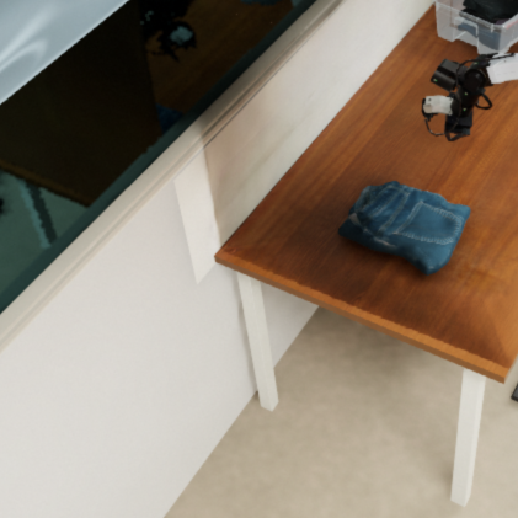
Any idea how wide the blue folded jeans at 431,247 is (m)?
To fit around the blue folded jeans at 431,247, the fingers should spread 0.30 m.
depth of the blue folded jeans at 431,247
(in m)
In camera coordinates, the blue folded jeans at 431,247 has a depth of 2.21 m.
